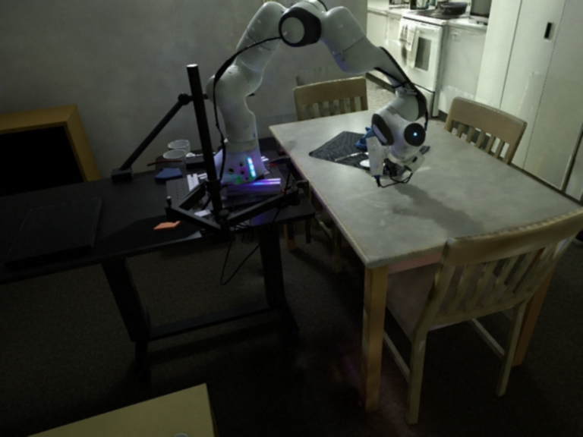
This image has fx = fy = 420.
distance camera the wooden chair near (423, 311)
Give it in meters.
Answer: 1.2
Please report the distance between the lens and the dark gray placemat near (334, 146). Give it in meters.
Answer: 1.9
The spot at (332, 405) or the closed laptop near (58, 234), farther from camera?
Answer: spot at (332, 405)
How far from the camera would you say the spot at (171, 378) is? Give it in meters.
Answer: 1.8
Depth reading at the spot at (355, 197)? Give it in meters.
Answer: 1.5
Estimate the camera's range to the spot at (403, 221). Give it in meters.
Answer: 1.3
